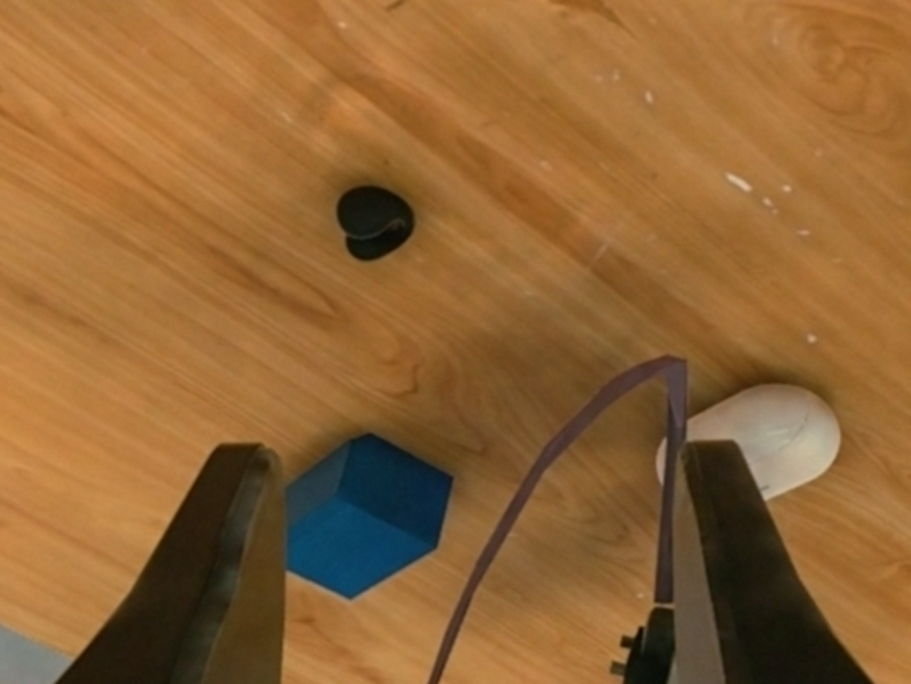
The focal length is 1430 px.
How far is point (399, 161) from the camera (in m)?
0.412
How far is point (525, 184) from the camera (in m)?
0.412
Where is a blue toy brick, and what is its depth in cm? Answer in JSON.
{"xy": [369, 490], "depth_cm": 51.4}
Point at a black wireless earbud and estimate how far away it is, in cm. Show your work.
Location: (362, 210)
Edge pixels: (346, 233), (407, 202)
Size in pixels = sqrt((407 - 346)**2 + (233 - 202)**2) = 68 px
Real size ~ 2.0 cm
Depth = focal length * real size / size in pixels = 1430 * 2.0 / 68 = 42.1 cm
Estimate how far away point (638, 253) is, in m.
0.427
